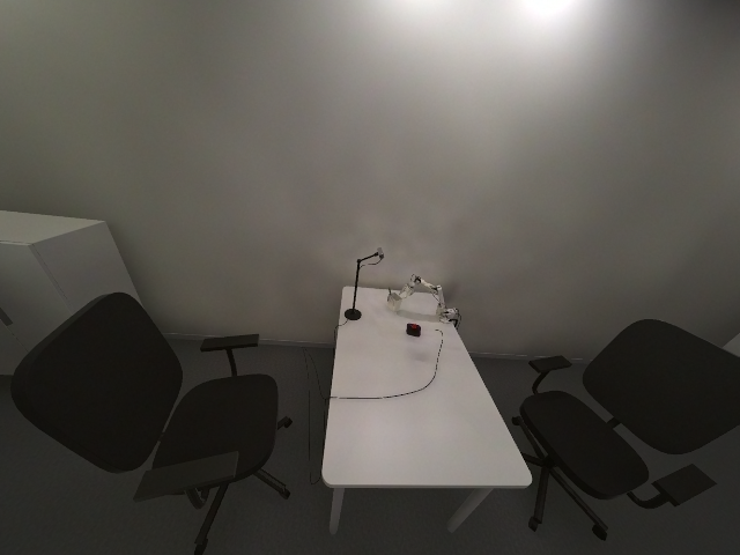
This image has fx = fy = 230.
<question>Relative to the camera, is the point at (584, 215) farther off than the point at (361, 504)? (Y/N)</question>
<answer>Y.</answer>
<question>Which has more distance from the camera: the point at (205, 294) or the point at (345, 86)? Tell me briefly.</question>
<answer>The farther one is the point at (205, 294).</answer>
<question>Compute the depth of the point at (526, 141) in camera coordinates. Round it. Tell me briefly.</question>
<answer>Looks like 138 cm.</answer>
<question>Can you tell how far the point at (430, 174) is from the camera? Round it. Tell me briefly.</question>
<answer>The camera is 145 cm from the point at (430, 174).</answer>
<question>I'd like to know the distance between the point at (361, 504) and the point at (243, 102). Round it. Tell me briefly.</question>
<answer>~225 cm</answer>
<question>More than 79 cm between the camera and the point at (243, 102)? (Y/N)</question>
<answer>Y.</answer>
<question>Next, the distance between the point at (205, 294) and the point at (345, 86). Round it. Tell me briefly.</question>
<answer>Around 173 cm, point to point.</answer>
